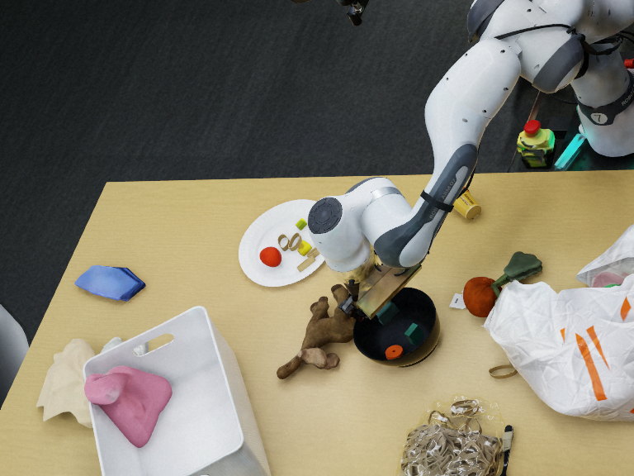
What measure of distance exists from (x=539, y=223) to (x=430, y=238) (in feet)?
1.501

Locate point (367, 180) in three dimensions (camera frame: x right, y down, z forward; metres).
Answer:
(0.090, -0.102, 2.869)

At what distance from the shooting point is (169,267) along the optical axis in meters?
3.553

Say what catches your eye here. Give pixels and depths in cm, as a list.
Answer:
- blue angular slab (106, 278): 358.2 cm
- brown toy moose (339, 328): 318.1 cm

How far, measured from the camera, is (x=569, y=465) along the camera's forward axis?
2.828 metres

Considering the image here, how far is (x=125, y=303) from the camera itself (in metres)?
3.538

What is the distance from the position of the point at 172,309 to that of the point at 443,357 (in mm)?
674

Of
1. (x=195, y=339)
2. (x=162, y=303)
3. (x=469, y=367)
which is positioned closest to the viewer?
(x=469, y=367)

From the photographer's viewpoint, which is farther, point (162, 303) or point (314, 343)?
point (162, 303)

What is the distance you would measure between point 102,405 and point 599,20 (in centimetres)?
121.0

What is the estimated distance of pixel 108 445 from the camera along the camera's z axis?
3127 millimetres

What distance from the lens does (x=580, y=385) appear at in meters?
2.813

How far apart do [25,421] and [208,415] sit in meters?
0.452

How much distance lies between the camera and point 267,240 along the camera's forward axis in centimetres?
347.7

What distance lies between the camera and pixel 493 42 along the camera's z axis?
2.737m

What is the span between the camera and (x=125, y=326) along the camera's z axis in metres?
3.494

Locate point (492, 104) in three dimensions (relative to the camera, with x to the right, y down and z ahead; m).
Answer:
(0.297, -0.225, 2.741)

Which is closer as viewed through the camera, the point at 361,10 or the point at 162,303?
the point at 361,10
